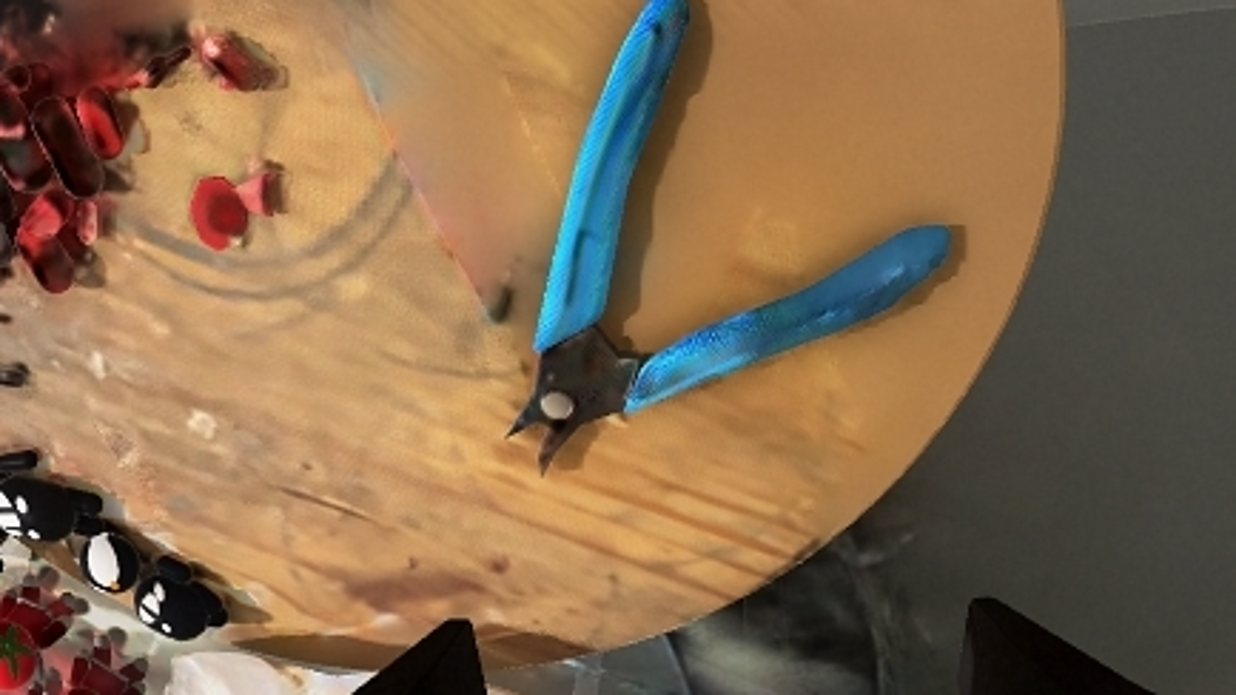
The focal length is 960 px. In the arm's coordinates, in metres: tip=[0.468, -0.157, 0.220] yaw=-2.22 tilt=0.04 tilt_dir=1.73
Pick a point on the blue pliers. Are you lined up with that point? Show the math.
Blue pliers: at (579, 272)
Going straight down, the gripper lands at: (714, 259)
Error right in the picture ≈ -0.032 m
Error up in the picture ≈ 0.001 m
Picture right, in the arm's axes = (cos(yaw), sin(yaw)) = (cos(-2.22), sin(-2.22)) = (-0.605, -0.797)
Picture up, in the arm's axes = (-sin(yaw), cos(yaw)) = (0.797, -0.605)
Move = error right · picture right + error up · picture up = -0.032 · (-0.605, -0.797) + 0.001 · (0.797, -0.605) = (0.020, 0.025) m
Target = tip + move = (0.468, -0.157) + (0.020, 0.025) = (0.488, -0.132) m
Length of the move = √(0.020² + 0.025²) = 0.032 m
Lined up (within 0.02 m)? 0.032 ≥ 0.02, so no
